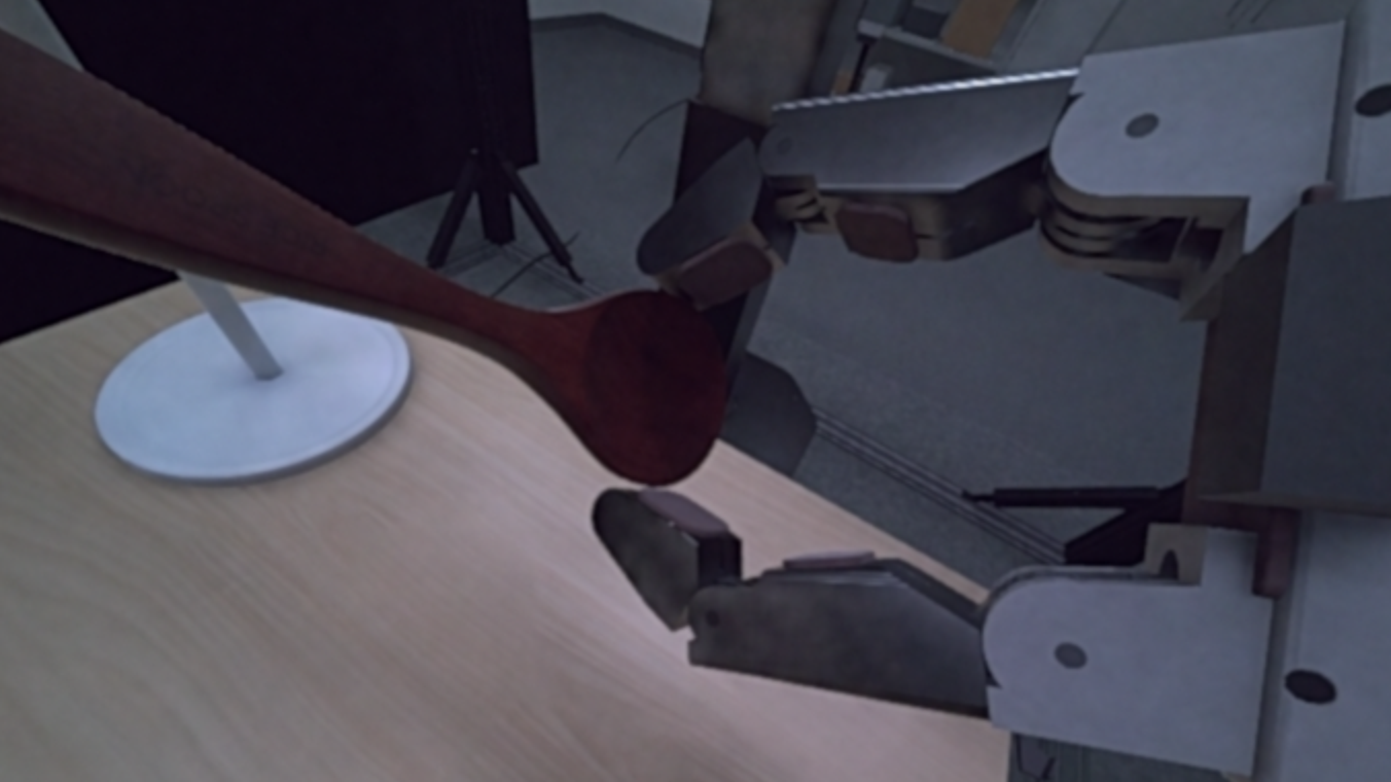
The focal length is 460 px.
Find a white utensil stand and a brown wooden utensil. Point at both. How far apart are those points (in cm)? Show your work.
White utensil stand: pixel (171, 416), depth ≈ 34.1 cm
Brown wooden utensil: pixel (640, 354), depth ≈ 17.5 cm
Gap in the image plane ≈ 36.1 cm
Depth gap = 34.1 - 17.5 = 16.6 cm
Distance = sqrt(gap in the image plane^2 + depth gap^2) = sqrt(36.1^2 + 16.6^2) = 39.7 cm
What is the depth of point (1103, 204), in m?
0.097
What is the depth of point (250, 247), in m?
0.079
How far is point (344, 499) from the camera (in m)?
0.335
